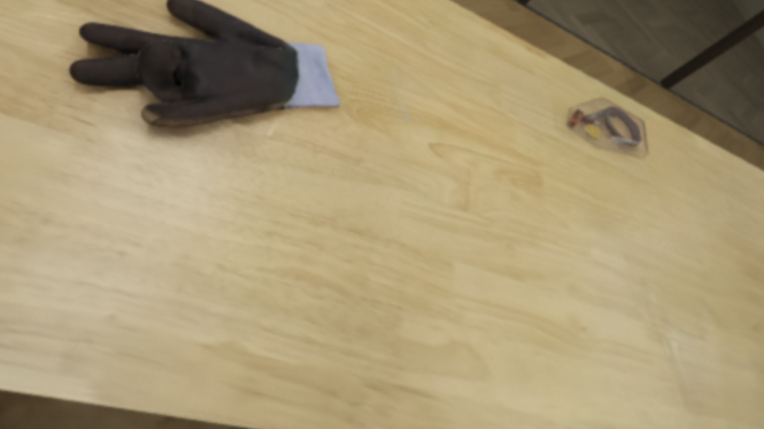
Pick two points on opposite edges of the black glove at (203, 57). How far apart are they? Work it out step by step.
Real size ≈ 18.1 cm
Opposite edges: (70, 75), (307, 44)
Size in the image = √((307 - 70)² + (75 - 44)²) = 239 px
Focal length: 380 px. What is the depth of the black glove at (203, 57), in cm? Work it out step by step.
Depth = focal length × real size / size in the image = 380 × 18.1 / 239 = 28.8 cm
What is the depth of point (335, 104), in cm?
34.4
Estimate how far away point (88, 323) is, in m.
0.204
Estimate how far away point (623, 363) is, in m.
0.349
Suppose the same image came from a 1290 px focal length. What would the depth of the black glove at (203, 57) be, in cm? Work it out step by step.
Depth = focal length × real size / size in the image = 1290 × 18.1 / 239 = 97.7 cm
